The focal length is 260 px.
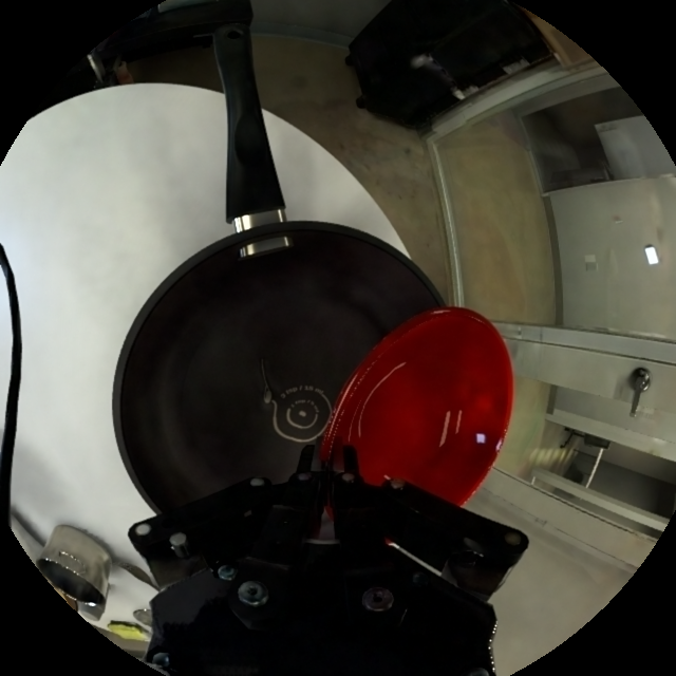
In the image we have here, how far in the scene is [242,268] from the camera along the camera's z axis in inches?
7.34

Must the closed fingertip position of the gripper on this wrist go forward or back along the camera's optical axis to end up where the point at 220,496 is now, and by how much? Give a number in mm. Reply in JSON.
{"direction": "back", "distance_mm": 62}

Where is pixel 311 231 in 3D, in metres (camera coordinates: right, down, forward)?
(-0.019, -0.074, 0.170)

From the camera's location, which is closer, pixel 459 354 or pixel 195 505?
pixel 195 505

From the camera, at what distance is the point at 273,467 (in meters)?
0.230

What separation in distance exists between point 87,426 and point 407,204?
1.360m

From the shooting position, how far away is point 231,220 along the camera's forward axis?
0.160 metres

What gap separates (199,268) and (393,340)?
12.6 cm

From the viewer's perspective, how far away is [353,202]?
0.785 feet

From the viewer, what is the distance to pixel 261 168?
5.58 inches

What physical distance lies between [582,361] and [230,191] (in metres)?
1.151

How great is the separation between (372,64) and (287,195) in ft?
4.235

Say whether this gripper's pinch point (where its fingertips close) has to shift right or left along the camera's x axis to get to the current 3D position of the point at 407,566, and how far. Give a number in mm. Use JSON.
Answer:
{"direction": "right", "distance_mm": 23}

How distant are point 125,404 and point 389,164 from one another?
136.5 cm

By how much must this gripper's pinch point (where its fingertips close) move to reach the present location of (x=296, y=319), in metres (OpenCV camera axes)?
(-0.032, -0.079, 0.089)

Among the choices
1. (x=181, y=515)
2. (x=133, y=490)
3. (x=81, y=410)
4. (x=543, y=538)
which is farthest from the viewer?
(x=543, y=538)

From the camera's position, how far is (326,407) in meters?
0.247

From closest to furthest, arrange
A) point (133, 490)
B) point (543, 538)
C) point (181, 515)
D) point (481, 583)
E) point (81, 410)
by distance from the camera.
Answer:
1. point (481, 583)
2. point (181, 515)
3. point (81, 410)
4. point (133, 490)
5. point (543, 538)

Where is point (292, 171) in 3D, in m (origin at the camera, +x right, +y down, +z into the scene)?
(-0.043, -0.157, 0.210)

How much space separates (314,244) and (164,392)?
0.559 ft

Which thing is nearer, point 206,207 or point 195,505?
point 195,505

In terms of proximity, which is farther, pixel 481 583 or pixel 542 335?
pixel 542 335

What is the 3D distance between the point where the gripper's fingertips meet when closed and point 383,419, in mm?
59

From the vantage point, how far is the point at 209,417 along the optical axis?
0.202 m

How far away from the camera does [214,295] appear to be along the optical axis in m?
0.187

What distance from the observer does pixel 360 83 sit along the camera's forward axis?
86.2cm

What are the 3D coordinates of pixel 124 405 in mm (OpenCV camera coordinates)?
(-143, 45, 130)
